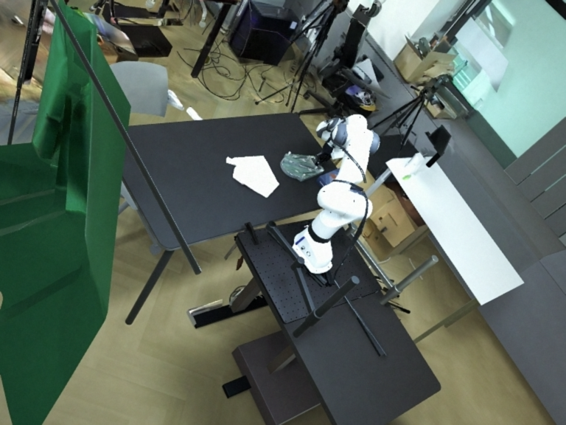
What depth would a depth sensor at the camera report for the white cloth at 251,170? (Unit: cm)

268

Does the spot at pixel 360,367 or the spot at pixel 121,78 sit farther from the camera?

spot at pixel 121,78

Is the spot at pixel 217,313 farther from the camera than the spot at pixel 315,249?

yes

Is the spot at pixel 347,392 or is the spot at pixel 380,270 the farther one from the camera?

spot at pixel 380,270

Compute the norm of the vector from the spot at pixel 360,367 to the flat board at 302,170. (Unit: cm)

113

